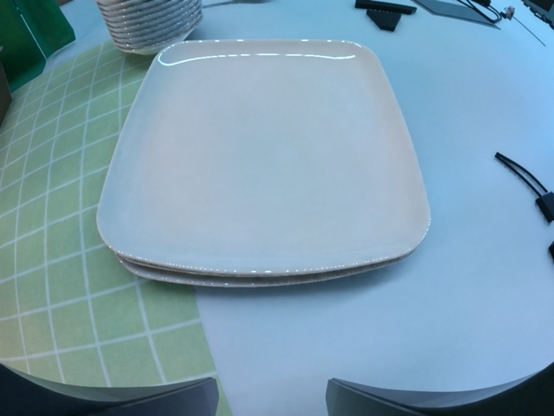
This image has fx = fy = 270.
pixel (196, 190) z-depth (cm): 19.1
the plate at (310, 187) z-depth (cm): 19.3
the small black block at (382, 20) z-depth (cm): 34.6
